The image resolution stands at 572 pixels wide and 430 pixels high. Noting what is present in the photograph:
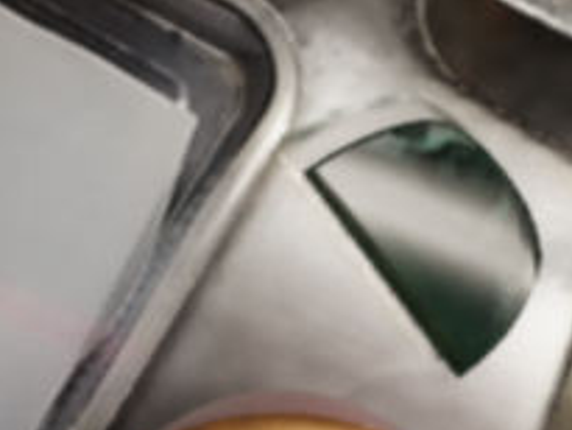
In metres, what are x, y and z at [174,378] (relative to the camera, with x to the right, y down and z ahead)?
(-0.039, 0.058, 0.275)

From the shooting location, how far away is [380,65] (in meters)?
0.297

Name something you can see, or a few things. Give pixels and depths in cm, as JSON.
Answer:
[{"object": "dark green scraper", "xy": [417, 191], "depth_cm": 28.4}]

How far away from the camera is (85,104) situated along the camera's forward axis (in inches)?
11.43

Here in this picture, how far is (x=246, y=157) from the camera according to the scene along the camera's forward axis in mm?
270

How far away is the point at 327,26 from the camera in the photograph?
299mm

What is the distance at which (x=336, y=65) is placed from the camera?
296 millimetres

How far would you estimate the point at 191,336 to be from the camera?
0.910 ft

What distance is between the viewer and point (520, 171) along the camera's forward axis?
0.289 metres

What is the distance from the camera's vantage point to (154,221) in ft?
0.930
